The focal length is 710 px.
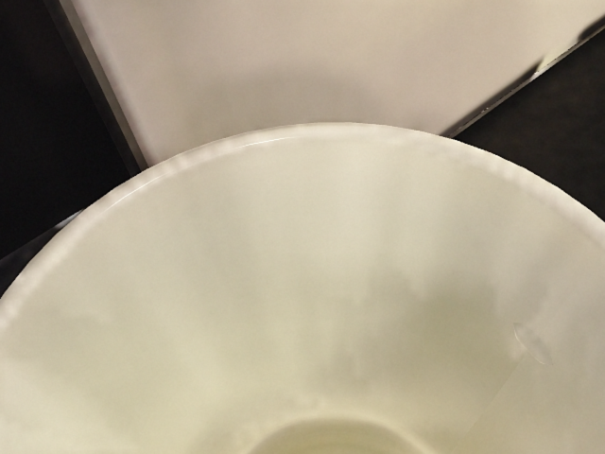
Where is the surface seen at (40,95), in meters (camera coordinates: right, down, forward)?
(-0.073, -0.037, 0.199)

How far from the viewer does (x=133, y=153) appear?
164 millimetres

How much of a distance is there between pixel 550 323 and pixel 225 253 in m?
0.053

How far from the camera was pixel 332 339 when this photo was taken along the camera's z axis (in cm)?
14.7

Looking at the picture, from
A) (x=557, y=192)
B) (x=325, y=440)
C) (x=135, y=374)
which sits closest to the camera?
(x=557, y=192)

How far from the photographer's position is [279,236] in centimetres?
12.1

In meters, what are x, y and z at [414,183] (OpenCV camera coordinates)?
(0.017, -0.007, 0.110)

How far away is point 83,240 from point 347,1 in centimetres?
10.7

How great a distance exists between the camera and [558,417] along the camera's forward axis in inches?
4.51

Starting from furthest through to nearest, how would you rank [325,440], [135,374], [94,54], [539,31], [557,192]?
[539,31]
[325,440]
[94,54]
[135,374]
[557,192]

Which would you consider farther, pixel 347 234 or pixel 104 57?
pixel 104 57

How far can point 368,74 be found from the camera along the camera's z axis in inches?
7.88

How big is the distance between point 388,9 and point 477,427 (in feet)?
0.360

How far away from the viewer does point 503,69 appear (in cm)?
24.2

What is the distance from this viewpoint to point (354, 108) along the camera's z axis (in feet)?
0.671

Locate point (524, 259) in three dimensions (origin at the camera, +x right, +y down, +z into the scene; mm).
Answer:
(33, 5, 107)

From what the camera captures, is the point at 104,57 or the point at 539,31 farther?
the point at 539,31

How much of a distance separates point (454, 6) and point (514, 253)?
121 mm

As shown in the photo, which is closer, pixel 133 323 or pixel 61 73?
pixel 133 323

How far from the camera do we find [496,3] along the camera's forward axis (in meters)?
0.219

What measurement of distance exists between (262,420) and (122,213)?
0.252 feet

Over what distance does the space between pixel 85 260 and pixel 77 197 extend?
0.467 ft

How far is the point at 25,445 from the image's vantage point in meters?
0.097
